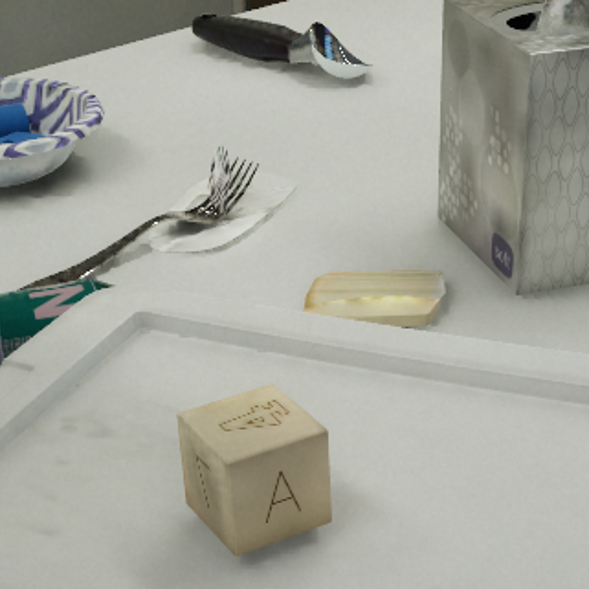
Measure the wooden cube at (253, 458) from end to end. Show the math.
True size: about 4.1 cm
Endpoints: (234, 395), (280, 541)
Apparent size = sqrt((280 - 234)^2 + (541 - 395)^2) = 153 px
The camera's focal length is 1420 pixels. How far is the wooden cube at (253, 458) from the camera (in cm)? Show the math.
Distance from the camera = focal length * true size / apparent size = 1420 * 4.1 / 153 = 38.1 cm
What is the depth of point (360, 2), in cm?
128.7
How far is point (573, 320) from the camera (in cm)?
73.5
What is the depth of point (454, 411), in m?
0.437
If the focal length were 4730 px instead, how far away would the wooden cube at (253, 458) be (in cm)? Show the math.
Distance from the camera = focal length * true size / apparent size = 4730 * 4.1 / 153 = 126.8 cm
